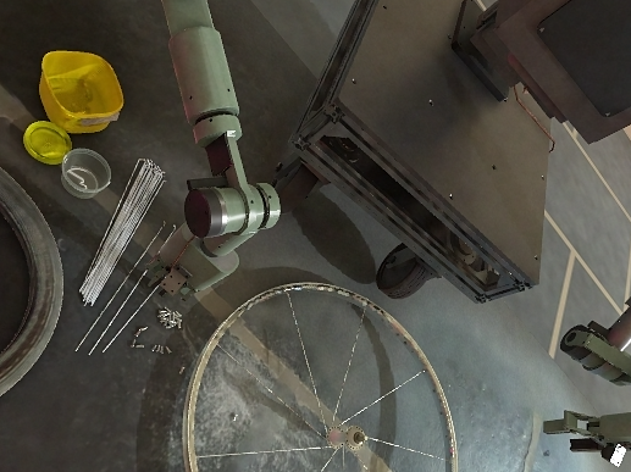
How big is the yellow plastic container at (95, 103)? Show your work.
True span: about 13.7 cm
Edge pixels: (39, 92), (121, 92)
Span in the image = 121 - 39 = 82 px
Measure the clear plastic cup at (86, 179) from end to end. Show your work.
True span: about 8.3 cm
Edge pixels: (86, 149), (86, 198)
Span in the image = 198 - 149 = 49 px
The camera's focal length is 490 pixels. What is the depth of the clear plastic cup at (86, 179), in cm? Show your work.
Depth = focal length * true span / span in the image = 490 * 8.3 / 49 = 83.0 cm
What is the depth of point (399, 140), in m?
0.81
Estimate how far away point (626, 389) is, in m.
1.89
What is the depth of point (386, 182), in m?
0.97
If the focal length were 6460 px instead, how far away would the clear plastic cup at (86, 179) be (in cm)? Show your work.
Depth = focal length * true span / span in the image = 6460 * 8.3 / 49 = 1094.2 cm
